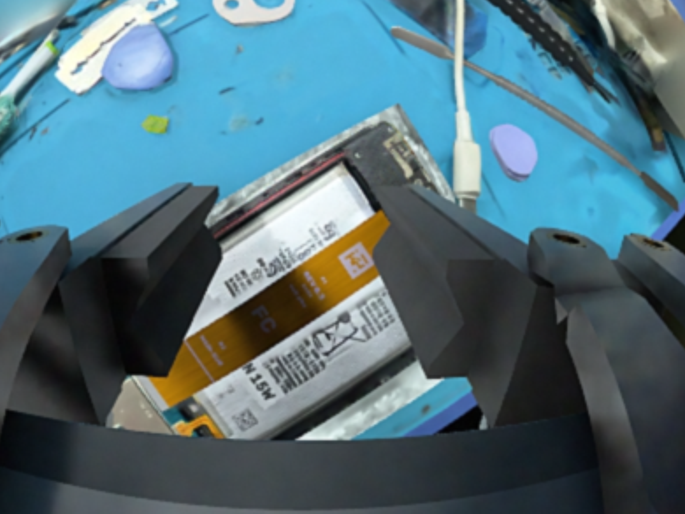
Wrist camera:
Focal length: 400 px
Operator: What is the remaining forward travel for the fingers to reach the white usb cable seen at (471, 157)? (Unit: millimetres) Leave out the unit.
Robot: 27
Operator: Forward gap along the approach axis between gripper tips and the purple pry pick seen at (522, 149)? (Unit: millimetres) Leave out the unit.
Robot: 34
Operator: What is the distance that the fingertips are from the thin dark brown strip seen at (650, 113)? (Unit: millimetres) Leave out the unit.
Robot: 183
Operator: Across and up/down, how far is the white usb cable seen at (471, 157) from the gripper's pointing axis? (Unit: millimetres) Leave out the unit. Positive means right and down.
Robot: 61, -17
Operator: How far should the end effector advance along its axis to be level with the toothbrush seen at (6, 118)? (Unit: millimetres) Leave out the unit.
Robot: 25
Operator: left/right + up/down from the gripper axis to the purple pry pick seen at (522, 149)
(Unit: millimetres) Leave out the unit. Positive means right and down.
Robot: 86, -21
